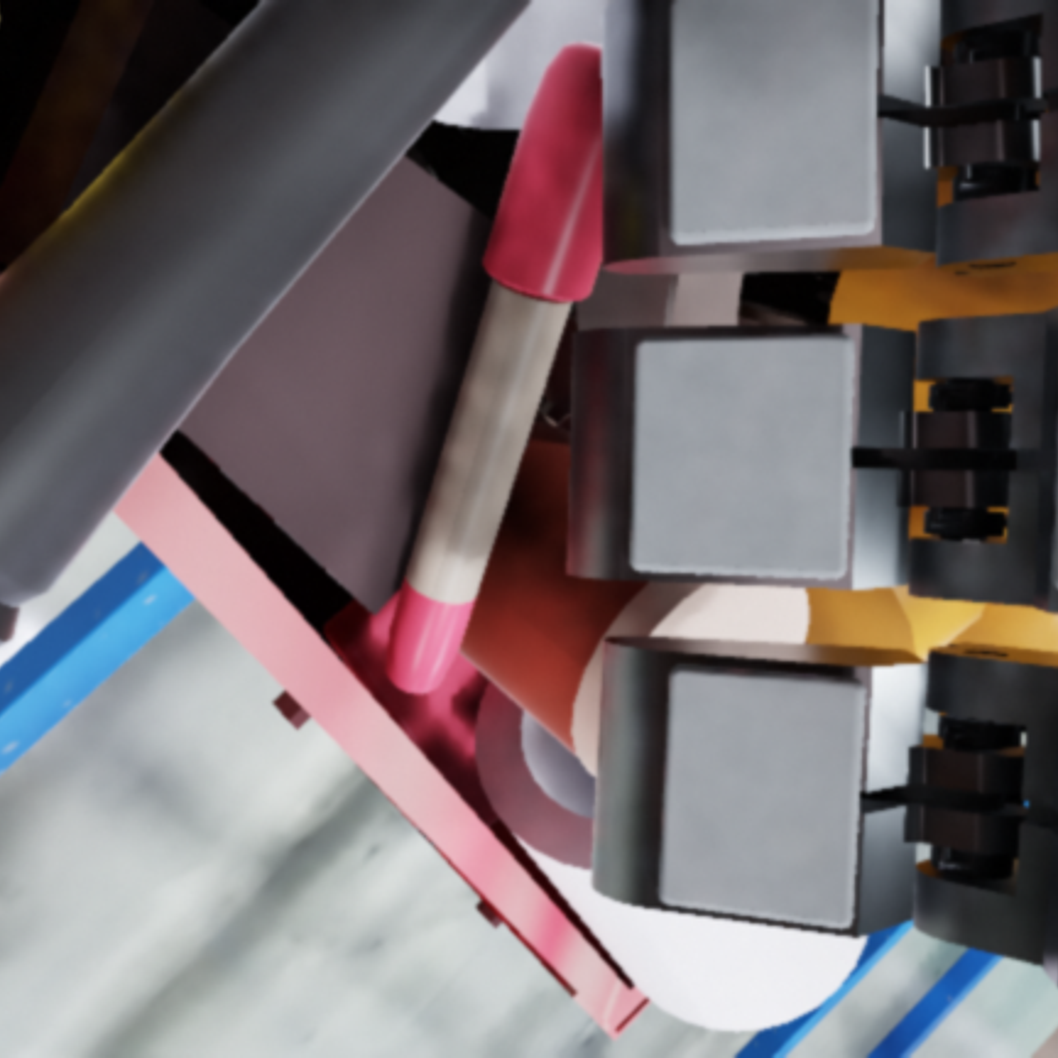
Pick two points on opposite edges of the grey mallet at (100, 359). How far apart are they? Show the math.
Actual size ≈ 2.2 cm
Endpoints: (0, 275), (178, 425)
Apparent size = √((178 - 0)² + (425 - 275)²) = 233 px
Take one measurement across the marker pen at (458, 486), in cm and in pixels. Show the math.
Actual size ≈ 1.1 cm
Endpoints: (433, 478), (506, 502)
Apparent size = √((506 - 433)² + (502 - 478)²) = 77 px
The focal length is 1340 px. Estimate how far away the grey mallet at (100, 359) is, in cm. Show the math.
Depth = focal length · actual size / apparent size = 1340 · 2.2 / 233 = 12.7 cm
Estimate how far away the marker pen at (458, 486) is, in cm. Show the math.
Depth = focal length · actual size / apparent size = 1340 · 1.1 / 77 = 19.1 cm
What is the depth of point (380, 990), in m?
1.55
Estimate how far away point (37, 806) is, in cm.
112.1
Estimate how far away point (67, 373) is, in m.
0.12
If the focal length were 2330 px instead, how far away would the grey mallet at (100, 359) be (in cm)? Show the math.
Depth = focal length · actual size / apparent size = 2330 · 2.2 / 233 = 22.0 cm
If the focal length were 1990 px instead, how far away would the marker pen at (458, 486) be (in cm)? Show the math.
Depth = focal length · actual size / apparent size = 1990 · 1.1 / 77 = 28.4 cm
